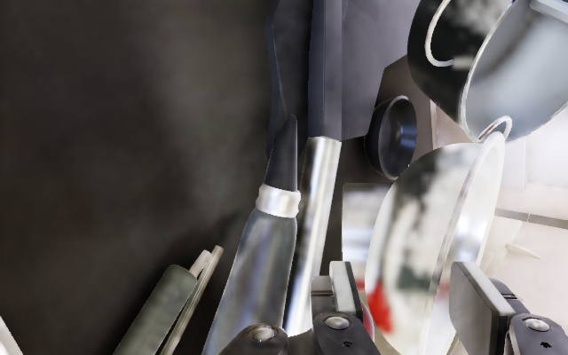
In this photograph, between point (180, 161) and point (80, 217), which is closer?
point (80, 217)

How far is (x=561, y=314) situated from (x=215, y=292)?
0.545 ft

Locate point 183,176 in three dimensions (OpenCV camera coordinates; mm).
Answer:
(-32, 0, 152)

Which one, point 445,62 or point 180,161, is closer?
point 180,161

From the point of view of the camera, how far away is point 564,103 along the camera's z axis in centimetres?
21.5

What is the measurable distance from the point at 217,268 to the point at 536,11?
0.187 metres

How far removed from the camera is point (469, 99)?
23.0 centimetres

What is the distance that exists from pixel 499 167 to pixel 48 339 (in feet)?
0.598

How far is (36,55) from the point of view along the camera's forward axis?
0.370ft

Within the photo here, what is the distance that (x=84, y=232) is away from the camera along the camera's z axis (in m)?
0.128

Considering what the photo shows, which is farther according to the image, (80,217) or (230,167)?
(230,167)

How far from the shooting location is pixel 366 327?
0.600 feet

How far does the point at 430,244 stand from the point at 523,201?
0.174m

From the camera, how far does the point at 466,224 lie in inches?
9.09

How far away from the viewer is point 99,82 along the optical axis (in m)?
0.126

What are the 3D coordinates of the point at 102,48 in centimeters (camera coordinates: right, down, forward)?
(-4.7, -3.4, 12.5)

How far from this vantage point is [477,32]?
0.539ft
